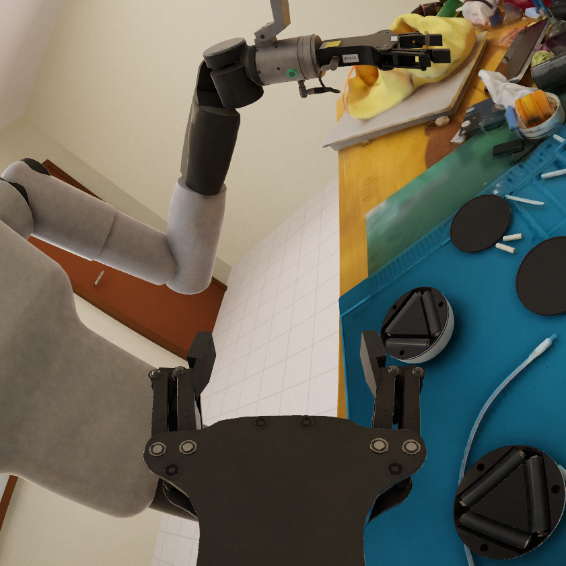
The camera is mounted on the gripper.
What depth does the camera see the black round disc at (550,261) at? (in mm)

Approx. 207 millimetres

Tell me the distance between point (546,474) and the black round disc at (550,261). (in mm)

Approx. 155 millimetres

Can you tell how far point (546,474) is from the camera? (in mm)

Approx. 126 millimetres

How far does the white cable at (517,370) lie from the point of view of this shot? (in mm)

Approx. 191 millimetres

